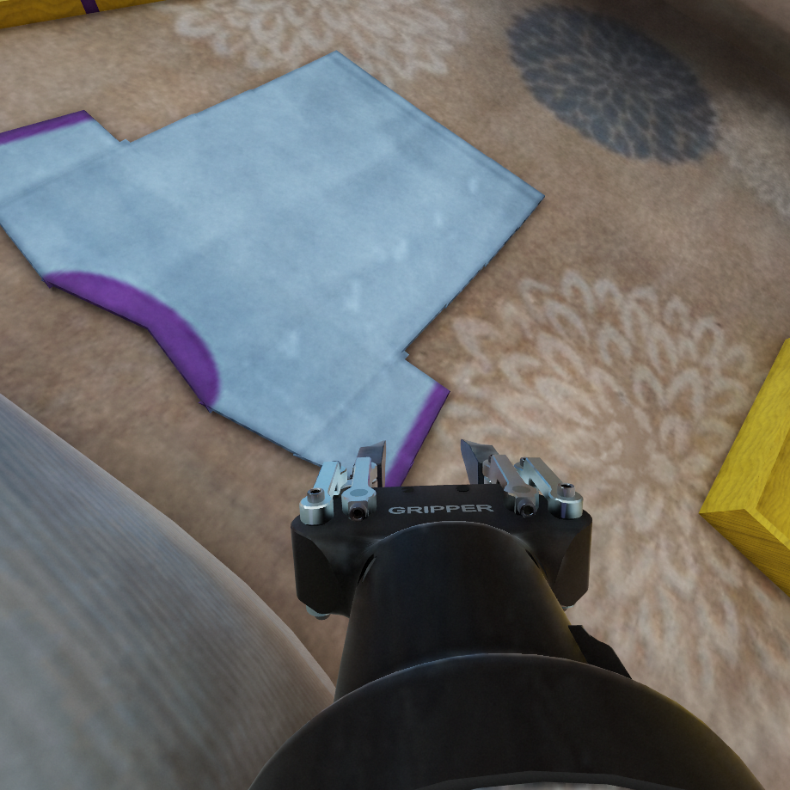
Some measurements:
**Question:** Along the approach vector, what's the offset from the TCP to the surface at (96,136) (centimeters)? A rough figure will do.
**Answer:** 18

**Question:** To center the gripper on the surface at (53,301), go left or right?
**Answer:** left

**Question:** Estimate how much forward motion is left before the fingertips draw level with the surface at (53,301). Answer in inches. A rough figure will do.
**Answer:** 4

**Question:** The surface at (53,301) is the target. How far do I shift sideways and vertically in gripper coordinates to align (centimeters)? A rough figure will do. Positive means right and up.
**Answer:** (-29, 9)

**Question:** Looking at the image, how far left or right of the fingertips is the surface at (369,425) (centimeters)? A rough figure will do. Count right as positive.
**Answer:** -4

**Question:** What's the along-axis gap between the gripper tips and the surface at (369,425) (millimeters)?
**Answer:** 80

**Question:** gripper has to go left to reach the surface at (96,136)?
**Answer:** yes

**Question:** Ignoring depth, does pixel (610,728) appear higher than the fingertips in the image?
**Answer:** no

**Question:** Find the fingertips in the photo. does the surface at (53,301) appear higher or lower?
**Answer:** higher

